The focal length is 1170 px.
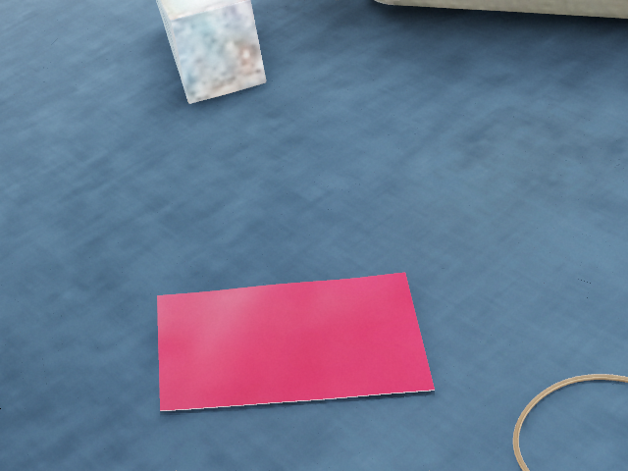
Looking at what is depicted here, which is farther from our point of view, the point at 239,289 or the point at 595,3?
the point at 595,3

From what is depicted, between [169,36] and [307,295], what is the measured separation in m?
0.135

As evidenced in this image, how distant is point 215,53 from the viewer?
41.1 cm

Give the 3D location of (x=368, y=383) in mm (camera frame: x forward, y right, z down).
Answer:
(305, 14, 38)

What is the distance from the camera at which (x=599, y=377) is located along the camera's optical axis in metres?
0.295

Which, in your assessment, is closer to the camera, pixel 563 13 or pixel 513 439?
pixel 513 439

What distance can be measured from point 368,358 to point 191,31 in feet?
0.489

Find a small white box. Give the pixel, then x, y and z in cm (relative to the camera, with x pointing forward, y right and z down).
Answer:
(220, 40), at (40.8, -3.3, -6.8)

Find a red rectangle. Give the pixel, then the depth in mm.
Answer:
[300, 332], 322 mm

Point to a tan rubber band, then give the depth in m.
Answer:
[547, 391], 0.294 m

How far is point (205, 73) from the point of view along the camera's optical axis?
0.415 meters

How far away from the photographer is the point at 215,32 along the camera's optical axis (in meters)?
0.406

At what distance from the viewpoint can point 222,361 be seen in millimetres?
318

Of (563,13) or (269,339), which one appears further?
(563,13)

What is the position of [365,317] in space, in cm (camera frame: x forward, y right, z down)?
(32.3, 1.4, 2.3)

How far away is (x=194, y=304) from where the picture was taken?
1.107ft

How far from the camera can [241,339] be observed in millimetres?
324

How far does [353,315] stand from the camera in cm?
32.4

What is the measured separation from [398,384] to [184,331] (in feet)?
0.213

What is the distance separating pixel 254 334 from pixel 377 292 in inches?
1.43
